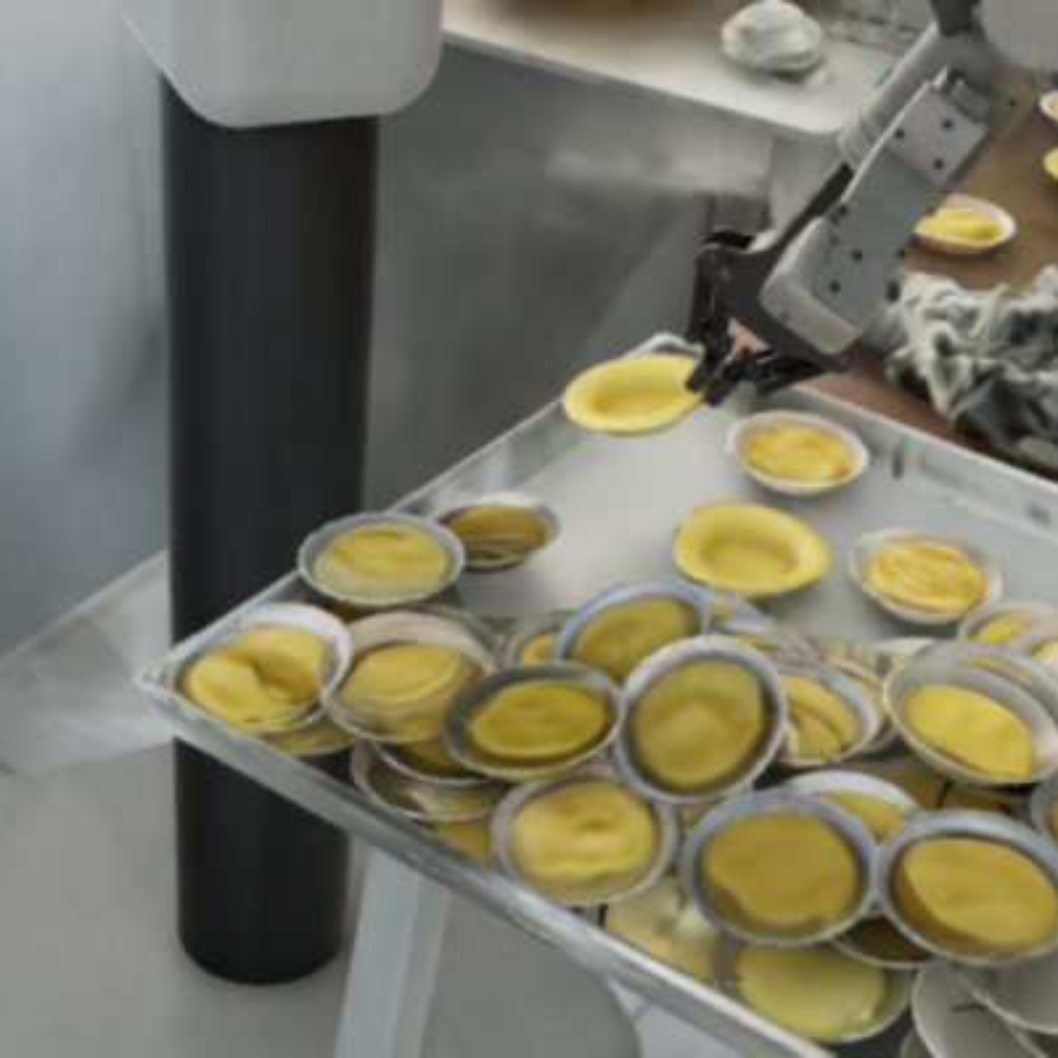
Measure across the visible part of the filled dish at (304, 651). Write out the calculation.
Actual span ≈ 4.5 cm
Edge pixels: (251, 667), (351, 638)
Apparent span = √((351 − 251)² + (667 − 638)²) = 104 px
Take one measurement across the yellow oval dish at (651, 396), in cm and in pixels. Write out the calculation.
Actual span ≈ 7.3 cm
Edge pixels: (564, 396), (706, 396)
Apparent span = 706 − 564 = 142 px
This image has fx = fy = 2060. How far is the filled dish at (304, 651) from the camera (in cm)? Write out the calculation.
Distance = focal length × actual span / apparent span = 2060 × 4.5 / 104 = 89.1 cm
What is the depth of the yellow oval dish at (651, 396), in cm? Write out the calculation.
Distance = focal length × actual span / apparent span = 2060 × 7.3 / 142 = 105.9 cm
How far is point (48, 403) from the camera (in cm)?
214.6
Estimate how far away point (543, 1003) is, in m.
1.525
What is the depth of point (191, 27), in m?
1.079
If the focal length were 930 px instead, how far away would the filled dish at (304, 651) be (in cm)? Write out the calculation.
Distance = focal length × actual span / apparent span = 930 × 4.5 / 104 = 40.2 cm
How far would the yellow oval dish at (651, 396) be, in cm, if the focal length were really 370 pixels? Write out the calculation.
Distance = focal length × actual span / apparent span = 370 × 7.3 / 142 = 19.0 cm
